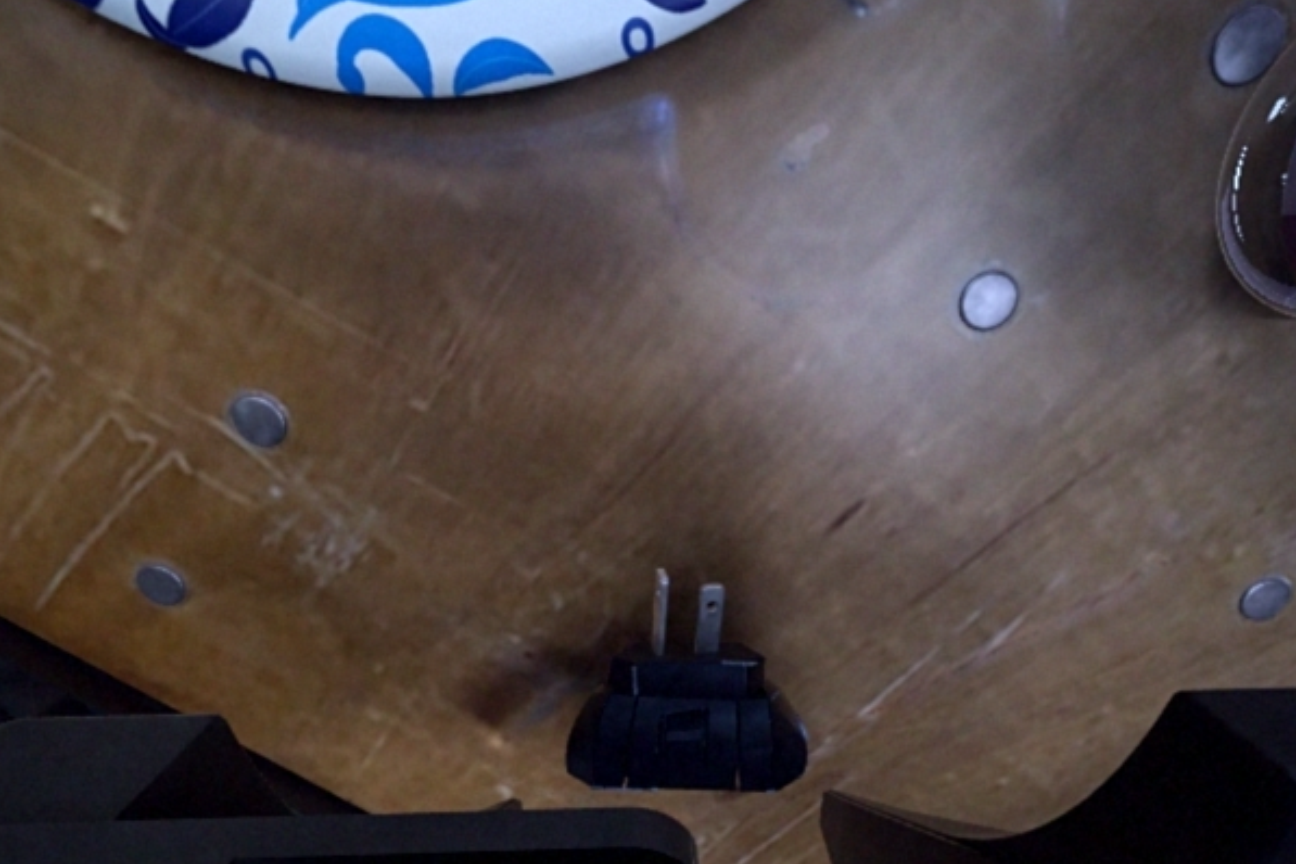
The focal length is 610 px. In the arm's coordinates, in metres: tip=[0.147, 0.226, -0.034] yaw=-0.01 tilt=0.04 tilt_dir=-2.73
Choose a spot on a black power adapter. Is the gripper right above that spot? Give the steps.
Black power adapter: at (700, 706)
Spot straight below the gripper: (672, 778)
Gap right in the image ~ 0.007 m
Gap up in the image ~ 0.019 m
Image right, in the arm's axes = (cos(yaw), sin(yaw)) = (cos(-0.01), sin(-0.01)) = (1.000, -0.010)
Image up, in the arm's axes = (-sin(yaw), cos(yaw)) = (0.010, 1.000)
Move = gap right * image right + gap up * image up = 0.007 * (1.000, -0.010) + 0.019 * (0.010, 1.000) = (0.007, 0.019) m
Goal = tip + move = (0.147, 0.226) + (0.007, 0.019) = (0.154, 0.245) m
Distance to move = sqrt(0.007**2 + 0.019**2) = 0.02025 m
Lined up (within 0.02 m)? 0.02025 >= 0.02, so no
